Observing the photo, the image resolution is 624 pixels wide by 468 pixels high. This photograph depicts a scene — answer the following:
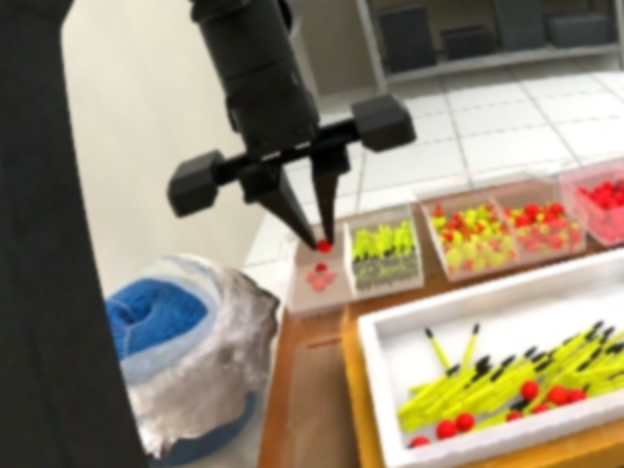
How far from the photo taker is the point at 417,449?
0.971 ft

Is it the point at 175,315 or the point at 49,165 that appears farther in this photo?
the point at 175,315

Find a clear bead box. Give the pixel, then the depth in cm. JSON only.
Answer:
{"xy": [601, 221], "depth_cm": 46.7}

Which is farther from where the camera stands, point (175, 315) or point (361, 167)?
point (361, 167)

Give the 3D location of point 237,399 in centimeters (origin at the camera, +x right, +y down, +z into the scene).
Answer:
(-7.3, 15.6, 54.1)

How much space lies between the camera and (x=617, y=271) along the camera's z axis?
40.0cm

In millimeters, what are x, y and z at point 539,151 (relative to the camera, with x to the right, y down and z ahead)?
(633, -254, 1570)

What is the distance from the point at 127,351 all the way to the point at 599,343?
417mm

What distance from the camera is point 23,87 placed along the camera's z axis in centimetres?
13.3

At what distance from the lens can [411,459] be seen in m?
0.291

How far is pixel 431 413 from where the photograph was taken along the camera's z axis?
325 millimetres

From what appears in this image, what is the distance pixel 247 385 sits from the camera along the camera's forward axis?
1.802 feet

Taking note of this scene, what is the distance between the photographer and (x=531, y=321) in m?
0.388

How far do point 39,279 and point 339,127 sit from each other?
1.075ft

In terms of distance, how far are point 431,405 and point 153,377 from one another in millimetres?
279

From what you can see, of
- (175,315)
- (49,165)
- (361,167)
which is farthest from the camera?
(361,167)

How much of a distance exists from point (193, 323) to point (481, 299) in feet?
0.928

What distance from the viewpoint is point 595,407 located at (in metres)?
0.282
